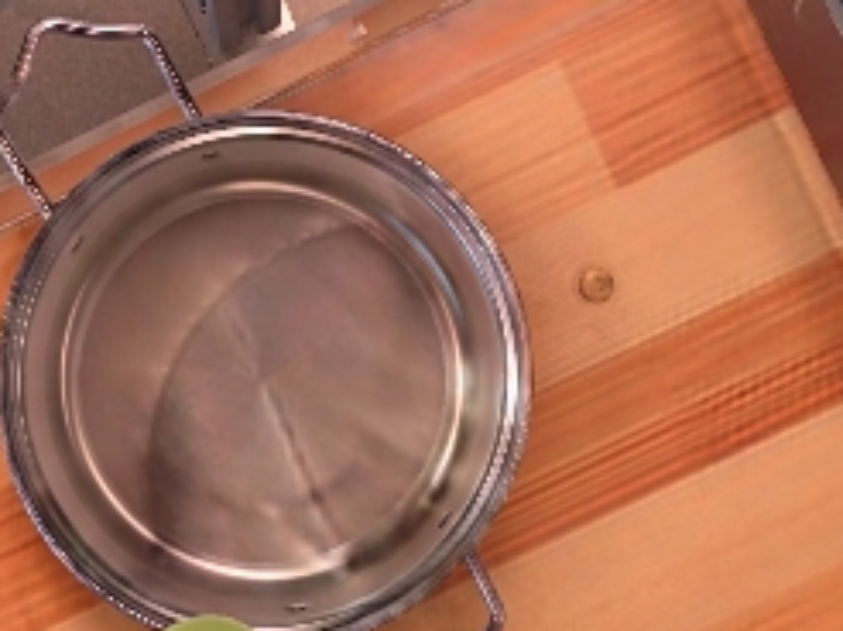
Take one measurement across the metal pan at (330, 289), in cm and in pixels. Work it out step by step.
Physical span ≈ 9.9 cm
Opposite edges: (131, 616), (357, 127)
Apparent span = √((357 − 131)² + (616 − 127)²) = 539 px
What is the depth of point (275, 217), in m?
0.24
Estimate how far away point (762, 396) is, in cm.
24.4
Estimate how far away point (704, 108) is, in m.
0.24
